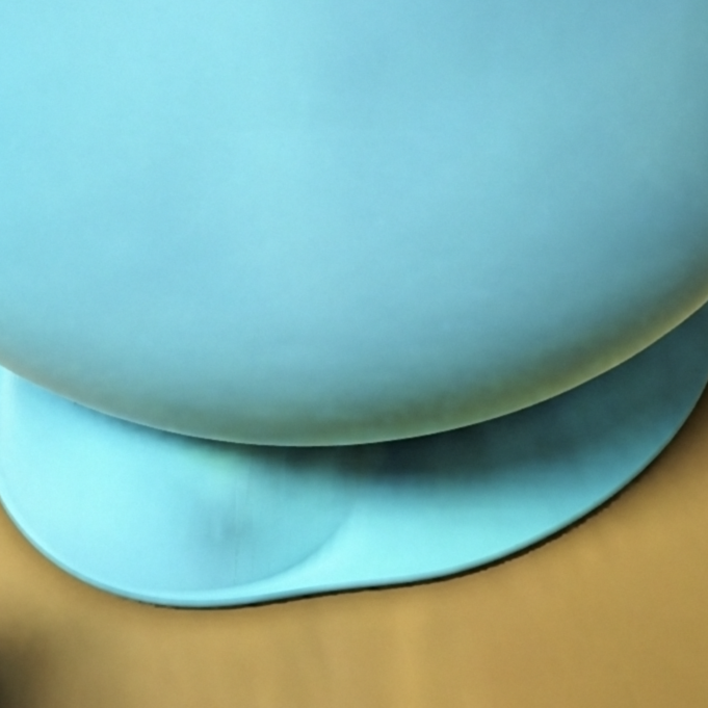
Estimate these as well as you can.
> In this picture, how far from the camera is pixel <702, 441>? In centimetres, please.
10.7 cm
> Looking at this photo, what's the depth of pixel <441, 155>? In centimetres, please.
5.6 cm
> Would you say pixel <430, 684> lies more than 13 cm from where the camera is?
No
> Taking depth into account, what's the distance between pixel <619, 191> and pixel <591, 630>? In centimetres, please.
5.0 cm
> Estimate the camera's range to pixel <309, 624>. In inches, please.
3.7 in
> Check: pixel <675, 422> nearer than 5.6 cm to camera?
No
